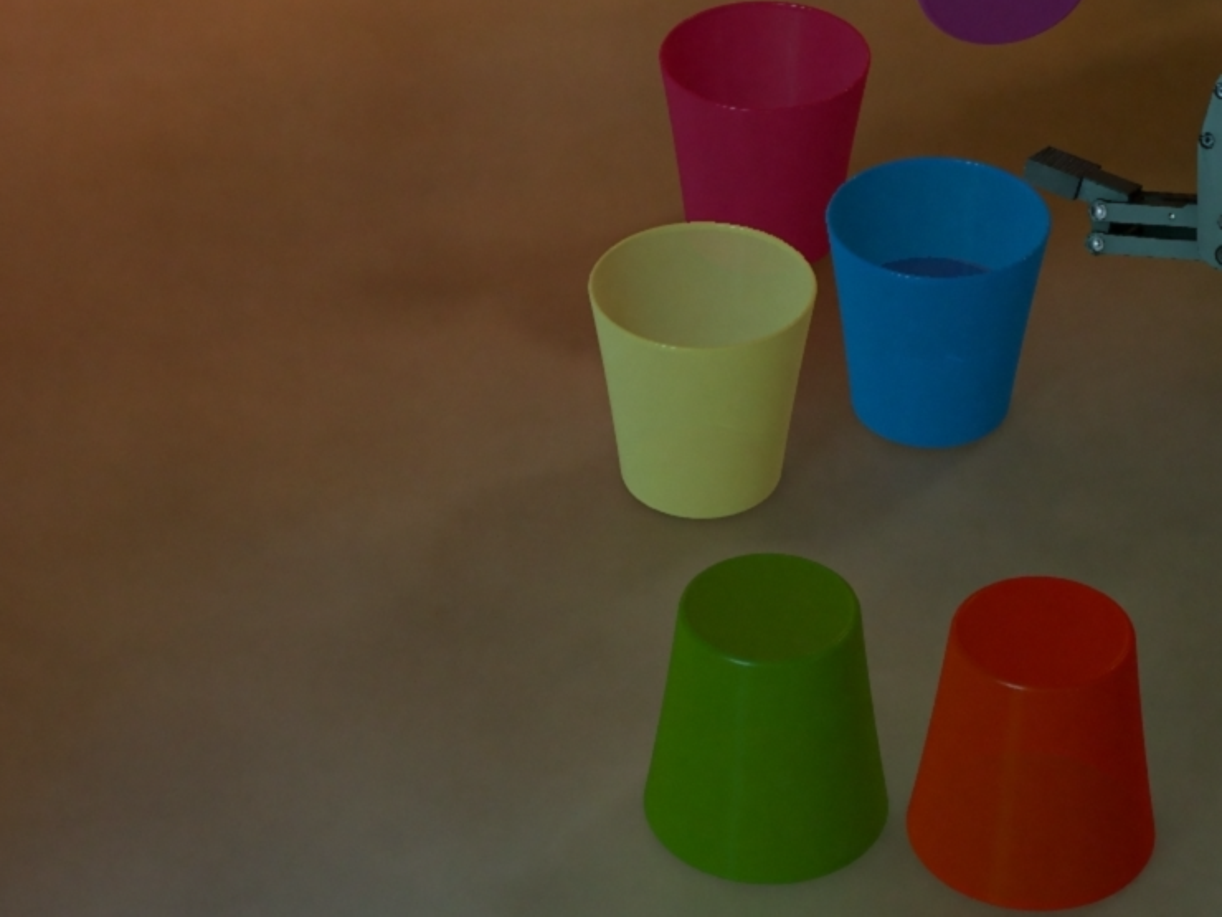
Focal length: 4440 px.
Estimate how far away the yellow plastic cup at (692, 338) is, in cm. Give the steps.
True size ≈ 10.2 cm
Edges: (658, 510), (715, 223)
Size in pixels = √((715 - 658)² + (510 - 223)²) = 293 px
Depth = focal length × true size / size in pixels = 4440 × 10.2 / 293 = 154.6 cm
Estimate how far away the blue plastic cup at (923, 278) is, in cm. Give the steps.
True size ≈ 10.3 cm
Edges: (886, 439), (952, 158)
Size in pixels = √((952 - 886)² + (439 - 158)²) = 289 px
Depth = focal length × true size / size in pixels = 4440 × 10.3 / 289 = 158.2 cm
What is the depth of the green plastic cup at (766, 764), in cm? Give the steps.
True size ≈ 10.3 cm
Edges: (766, 553), (766, 883)
Size in pixels = 883 - 553 = 330 px
Depth = focal length × true size / size in pixels = 4440 × 10.3 / 330 = 138.6 cm
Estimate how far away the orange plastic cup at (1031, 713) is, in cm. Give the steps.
True size ≈ 10.3 cm
Edges: (1031, 576), (1031, 909)
Size in pixels = 909 - 576 = 333 px
Depth = focal length × true size / size in pixels = 4440 × 10.3 / 333 = 137.3 cm
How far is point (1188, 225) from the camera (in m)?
1.347
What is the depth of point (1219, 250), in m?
1.341
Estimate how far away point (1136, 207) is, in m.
1.354
